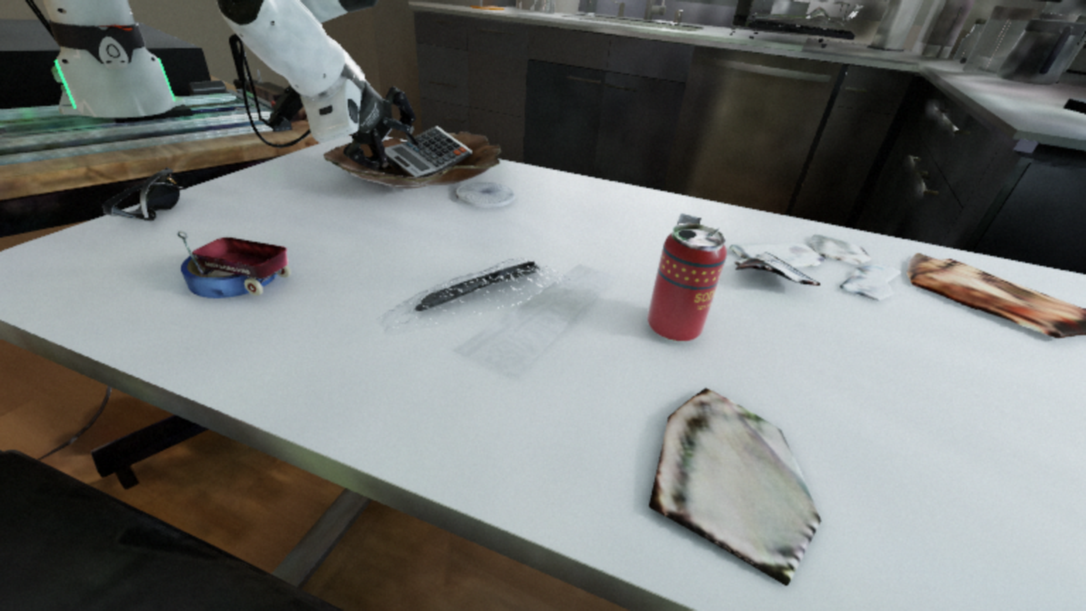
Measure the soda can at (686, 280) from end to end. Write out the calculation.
Actual size ≈ 13.1 cm
Opposite edges: (672, 340), (701, 224)
Size in the image = √((701 − 672)² + (340 − 224)²) = 120 px
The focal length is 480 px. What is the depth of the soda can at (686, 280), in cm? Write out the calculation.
Distance = focal length × actual size ÷ size in the image = 480 × 13.1 ÷ 120 = 52.4 cm
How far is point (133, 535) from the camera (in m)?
0.531
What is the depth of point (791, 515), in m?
0.367
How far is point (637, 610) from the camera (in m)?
0.336
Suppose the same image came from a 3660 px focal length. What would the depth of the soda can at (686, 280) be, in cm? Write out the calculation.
Distance = focal length × actual size ÷ size in the image = 3660 × 13.1 ÷ 120 = 399.6 cm
